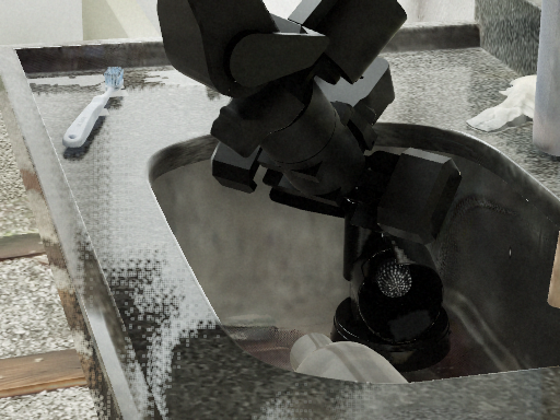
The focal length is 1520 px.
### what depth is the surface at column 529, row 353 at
I'd estimate 114.8cm.

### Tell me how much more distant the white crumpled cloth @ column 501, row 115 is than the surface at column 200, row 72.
Depth difference is 26.2cm.

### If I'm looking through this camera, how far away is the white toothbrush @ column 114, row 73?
129.1cm from the camera.

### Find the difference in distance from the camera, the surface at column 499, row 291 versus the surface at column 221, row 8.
The gap is 26.1cm.

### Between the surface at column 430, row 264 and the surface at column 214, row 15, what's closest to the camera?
Pretty sure it's the surface at column 214, row 15.

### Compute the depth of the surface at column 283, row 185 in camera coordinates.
About 110.1cm.

